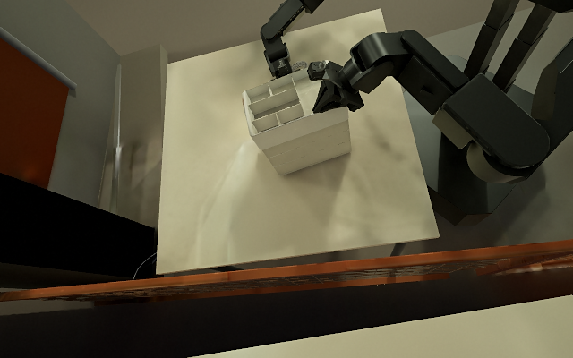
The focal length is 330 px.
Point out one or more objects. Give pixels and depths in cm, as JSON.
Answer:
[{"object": "white drawer organizer", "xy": [301, 143], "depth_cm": 86.4}]

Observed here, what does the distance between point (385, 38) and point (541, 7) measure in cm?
48.5

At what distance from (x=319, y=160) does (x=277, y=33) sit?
0.407 meters

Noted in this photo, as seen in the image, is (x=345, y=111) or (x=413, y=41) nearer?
(x=413, y=41)

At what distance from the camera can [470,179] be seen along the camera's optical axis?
1.355 m

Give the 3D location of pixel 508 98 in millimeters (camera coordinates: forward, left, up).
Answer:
(536, -357, 129)

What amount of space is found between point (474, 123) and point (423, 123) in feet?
3.291

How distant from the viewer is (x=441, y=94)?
594 mm

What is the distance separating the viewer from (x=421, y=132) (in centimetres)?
147.1

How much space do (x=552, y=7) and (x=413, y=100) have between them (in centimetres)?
88.6

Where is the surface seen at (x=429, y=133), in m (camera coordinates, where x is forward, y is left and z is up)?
(1.461, -0.627, 0.198)

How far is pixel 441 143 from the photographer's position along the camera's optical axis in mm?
1433

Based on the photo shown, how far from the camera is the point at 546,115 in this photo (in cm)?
55.7

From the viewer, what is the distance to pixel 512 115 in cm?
53.1

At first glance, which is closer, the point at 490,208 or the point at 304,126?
the point at 304,126

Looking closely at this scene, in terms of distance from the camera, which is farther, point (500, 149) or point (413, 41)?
point (413, 41)

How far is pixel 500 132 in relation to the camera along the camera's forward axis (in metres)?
0.531

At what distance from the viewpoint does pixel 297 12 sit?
100.1 cm
